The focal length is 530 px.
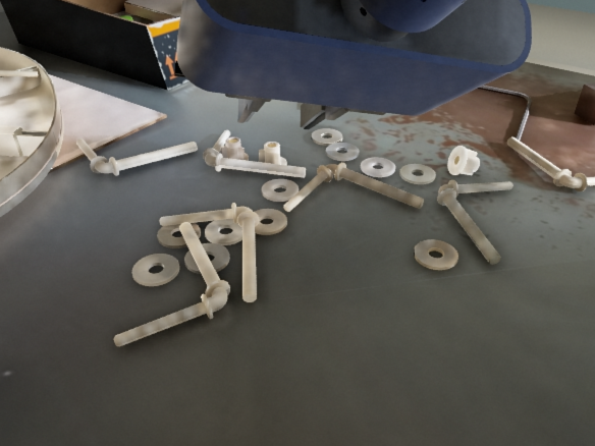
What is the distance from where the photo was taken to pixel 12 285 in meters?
0.330

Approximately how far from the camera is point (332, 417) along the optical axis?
0.255 m

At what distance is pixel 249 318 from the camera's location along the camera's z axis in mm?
307

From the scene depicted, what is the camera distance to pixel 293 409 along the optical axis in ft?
0.850

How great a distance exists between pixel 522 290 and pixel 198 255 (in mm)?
201

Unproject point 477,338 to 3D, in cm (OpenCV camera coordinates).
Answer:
(10.0, 6.4, 29.4)

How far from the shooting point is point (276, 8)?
0.216 m

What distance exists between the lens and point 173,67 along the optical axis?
570 millimetres

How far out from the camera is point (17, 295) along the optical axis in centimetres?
32.3

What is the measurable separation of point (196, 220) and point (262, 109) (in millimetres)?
201

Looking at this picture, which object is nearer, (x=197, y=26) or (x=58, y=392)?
(x=197, y=26)

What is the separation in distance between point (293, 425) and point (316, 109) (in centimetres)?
21.1

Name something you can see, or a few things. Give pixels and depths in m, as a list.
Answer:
- washer (270, 184): 0.416 m

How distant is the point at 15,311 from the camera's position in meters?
0.313

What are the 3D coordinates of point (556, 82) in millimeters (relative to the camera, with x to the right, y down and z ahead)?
(291, -157, 592)

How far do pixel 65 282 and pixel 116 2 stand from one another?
0.591m

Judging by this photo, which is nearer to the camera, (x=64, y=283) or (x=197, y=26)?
(x=197, y=26)
